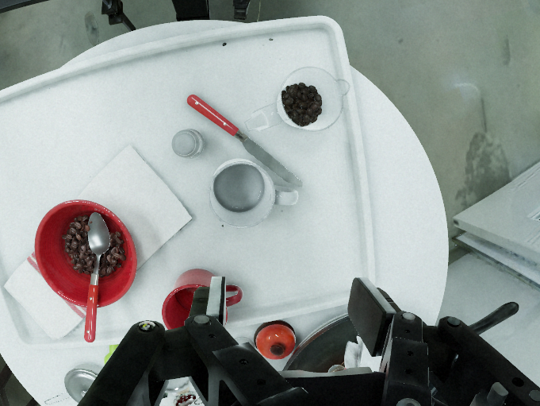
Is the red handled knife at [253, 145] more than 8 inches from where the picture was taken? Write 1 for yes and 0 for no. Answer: 1
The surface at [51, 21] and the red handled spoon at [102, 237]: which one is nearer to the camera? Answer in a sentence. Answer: The surface at [51, 21] and the red handled spoon at [102, 237] differ in depth, and the closer of them is the red handled spoon at [102, 237].
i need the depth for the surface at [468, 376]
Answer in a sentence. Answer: As far as I can tell, the surface at [468, 376] is 3.8 inches from the camera.
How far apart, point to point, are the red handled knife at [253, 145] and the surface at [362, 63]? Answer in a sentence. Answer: From the red handled knife at [253, 145] to the surface at [362, 63] it is 36.9 inches.
